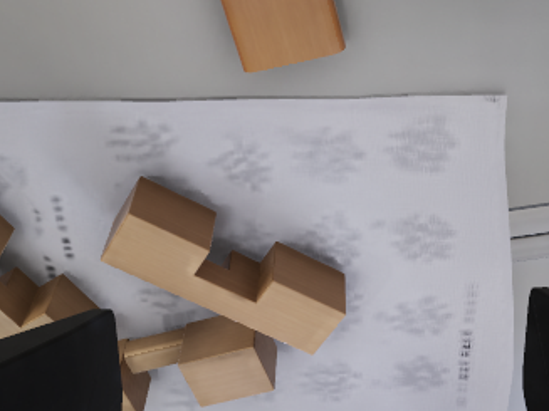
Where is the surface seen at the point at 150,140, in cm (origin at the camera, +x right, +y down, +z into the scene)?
(-3.5, -1.9, 26.0)

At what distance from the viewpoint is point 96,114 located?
25.7 cm

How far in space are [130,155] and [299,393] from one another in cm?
10.6

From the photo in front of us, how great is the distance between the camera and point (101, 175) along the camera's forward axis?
0.879ft

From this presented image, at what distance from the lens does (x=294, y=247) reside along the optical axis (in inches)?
10.99

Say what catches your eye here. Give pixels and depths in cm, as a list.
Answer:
- slotted wood stick (287, 4): 22.7 cm
- notched wood stick (294, 296): 26.4 cm

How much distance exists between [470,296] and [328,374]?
57mm

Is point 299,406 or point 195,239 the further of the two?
point 299,406

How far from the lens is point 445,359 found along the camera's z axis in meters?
0.302

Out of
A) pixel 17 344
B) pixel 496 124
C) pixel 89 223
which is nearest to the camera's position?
pixel 17 344

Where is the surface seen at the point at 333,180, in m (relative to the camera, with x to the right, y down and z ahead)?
(0.017, -0.007, 0.265)

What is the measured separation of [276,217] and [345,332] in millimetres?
50

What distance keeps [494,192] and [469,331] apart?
54 mm

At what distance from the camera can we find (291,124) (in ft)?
0.839

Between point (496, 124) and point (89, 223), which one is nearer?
point (496, 124)

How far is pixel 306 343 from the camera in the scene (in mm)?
274

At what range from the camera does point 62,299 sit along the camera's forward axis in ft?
0.924

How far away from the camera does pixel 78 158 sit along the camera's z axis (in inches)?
10.44
